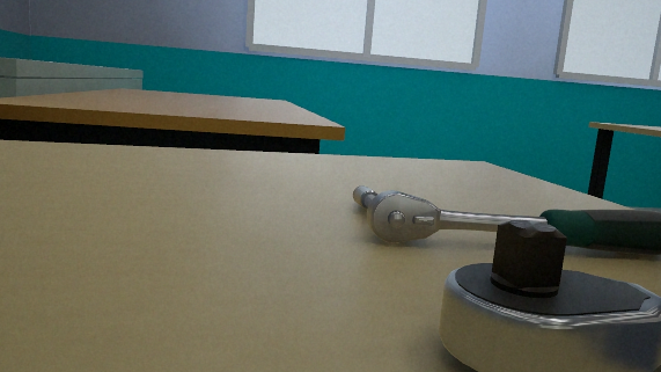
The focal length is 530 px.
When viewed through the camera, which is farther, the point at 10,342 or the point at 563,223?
the point at 563,223

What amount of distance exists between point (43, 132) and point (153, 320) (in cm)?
85.4

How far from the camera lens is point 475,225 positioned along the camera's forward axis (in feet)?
0.830

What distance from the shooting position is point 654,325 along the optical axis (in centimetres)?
12.9

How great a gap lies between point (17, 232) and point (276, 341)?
14.2 cm

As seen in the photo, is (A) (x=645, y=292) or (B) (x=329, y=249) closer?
(A) (x=645, y=292)

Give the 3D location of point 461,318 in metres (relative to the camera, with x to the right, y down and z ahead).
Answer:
(0.033, 0.033, 0.133)

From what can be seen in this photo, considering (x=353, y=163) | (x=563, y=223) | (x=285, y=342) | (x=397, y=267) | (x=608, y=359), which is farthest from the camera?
(x=353, y=163)

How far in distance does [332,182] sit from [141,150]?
0.199 meters

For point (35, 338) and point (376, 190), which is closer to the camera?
point (35, 338)

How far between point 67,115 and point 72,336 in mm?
818

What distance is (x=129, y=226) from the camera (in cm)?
24.5

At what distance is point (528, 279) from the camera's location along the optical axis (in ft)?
0.437

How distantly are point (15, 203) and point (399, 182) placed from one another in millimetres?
264

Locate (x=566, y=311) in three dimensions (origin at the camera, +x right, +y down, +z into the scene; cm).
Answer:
(5.6, 3.0, 12.5)

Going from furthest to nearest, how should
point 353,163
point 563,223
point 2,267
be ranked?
point 353,163, point 563,223, point 2,267

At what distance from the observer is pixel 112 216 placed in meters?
0.260

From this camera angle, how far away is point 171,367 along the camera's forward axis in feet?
0.427

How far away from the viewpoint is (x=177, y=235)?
0.777ft

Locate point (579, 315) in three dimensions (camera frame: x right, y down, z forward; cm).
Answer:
(5.9, 3.0, 12.5)

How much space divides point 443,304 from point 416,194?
0.240 m

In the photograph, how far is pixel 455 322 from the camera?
0.441 ft

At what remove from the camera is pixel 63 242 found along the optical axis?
0.215 meters
